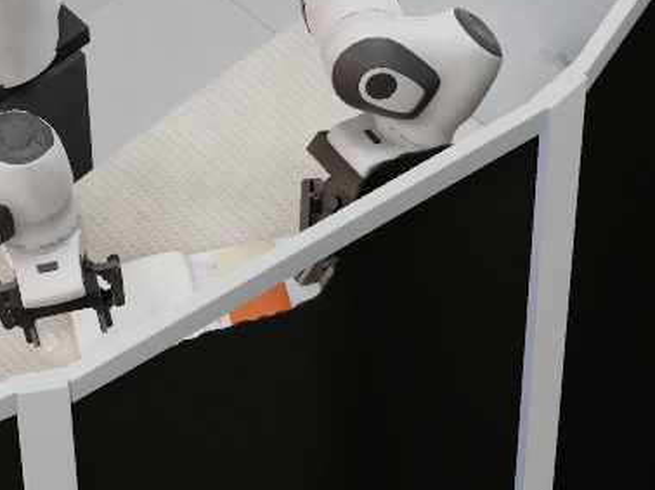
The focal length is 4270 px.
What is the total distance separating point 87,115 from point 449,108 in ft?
1.991

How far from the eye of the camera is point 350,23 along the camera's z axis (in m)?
4.318

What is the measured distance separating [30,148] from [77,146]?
2.174 ft

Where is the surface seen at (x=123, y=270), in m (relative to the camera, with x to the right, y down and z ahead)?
(-0.216, 0.028, 4.538)

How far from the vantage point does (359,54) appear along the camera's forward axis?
429.2cm

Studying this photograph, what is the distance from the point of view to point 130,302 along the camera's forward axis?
4.514 metres

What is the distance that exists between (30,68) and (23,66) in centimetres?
1.0

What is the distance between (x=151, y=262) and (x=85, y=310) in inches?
3.50

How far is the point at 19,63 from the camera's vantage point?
4658 millimetres

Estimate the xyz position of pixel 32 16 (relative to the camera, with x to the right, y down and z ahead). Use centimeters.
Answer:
(-32.0, -24.8, 462.9)

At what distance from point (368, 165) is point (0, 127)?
393mm

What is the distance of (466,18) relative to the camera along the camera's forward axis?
171.13 inches

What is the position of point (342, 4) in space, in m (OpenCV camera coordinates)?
(0.015, -0.245, 4.346)

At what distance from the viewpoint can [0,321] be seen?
14.451 ft

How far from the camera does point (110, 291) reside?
4422mm

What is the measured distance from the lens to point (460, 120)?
4.369 metres

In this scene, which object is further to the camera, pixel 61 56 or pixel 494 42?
pixel 61 56

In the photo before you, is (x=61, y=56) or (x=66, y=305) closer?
(x=66, y=305)

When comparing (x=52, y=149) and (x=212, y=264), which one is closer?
(x=52, y=149)

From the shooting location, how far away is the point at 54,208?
422.7 cm

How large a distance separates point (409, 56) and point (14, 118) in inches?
16.14
